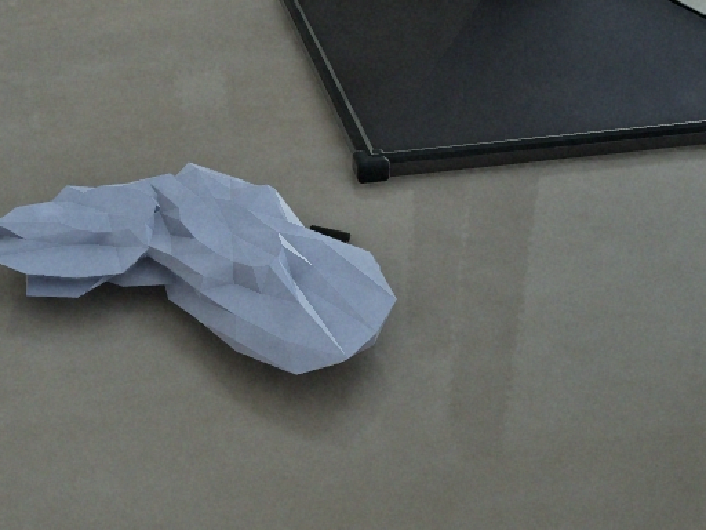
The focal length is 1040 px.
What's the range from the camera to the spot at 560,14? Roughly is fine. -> 0.87 m or so.
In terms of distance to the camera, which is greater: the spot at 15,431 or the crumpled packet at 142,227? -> That's the crumpled packet at 142,227.
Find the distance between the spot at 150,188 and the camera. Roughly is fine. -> Its depth is about 0.66 m.
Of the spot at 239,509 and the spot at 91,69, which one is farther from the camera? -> My answer is the spot at 91,69.
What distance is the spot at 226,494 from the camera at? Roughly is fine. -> Its depth is about 0.50 m.
